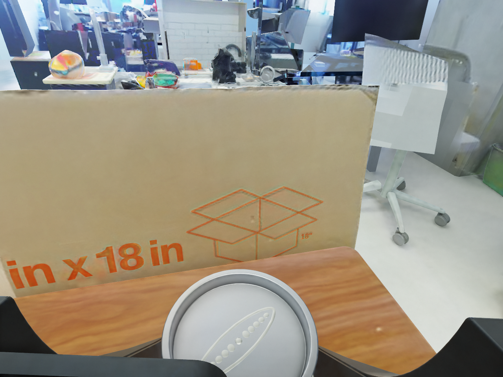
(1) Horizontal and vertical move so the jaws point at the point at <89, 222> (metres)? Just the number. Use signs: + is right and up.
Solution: (-0.147, +0.007)
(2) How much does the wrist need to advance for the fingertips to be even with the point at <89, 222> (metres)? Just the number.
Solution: 0.129
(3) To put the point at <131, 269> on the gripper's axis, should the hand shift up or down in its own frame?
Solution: down
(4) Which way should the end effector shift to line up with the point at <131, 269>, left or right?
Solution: left
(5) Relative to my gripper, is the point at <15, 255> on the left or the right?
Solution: left
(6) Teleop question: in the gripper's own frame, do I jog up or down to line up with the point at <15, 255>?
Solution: down
